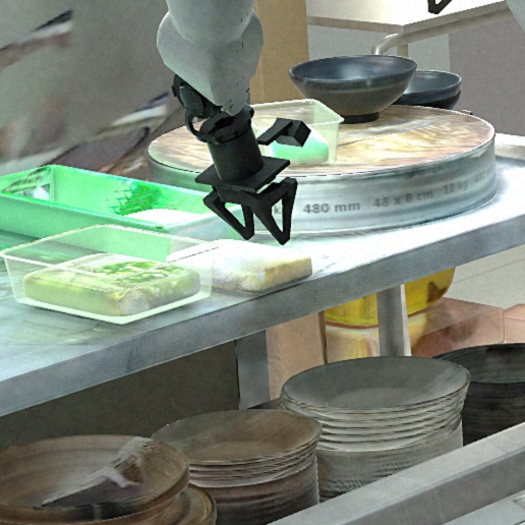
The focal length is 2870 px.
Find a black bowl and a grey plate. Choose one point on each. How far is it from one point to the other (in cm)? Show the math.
Black bowl: at (369, 88), depth ≈ 391.7 cm
Grey plate: at (321, 386), depth ≈ 387.9 cm
Difference in the image plane ≈ 41.1 cm
Depth difference = 391.7 - 387.9 = 3.8 cm
Total distance = √(difference in the image plane² + depth difference²) = √(41.1² + 3.8²) = 41.3 cm
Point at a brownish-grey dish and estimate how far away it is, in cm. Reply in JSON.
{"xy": [234, 442], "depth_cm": 374.8}
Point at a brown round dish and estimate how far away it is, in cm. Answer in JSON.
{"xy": [46, 506], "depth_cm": 351.8}
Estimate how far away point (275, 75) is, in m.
5.430
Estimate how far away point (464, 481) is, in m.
2.807
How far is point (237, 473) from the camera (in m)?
3.594
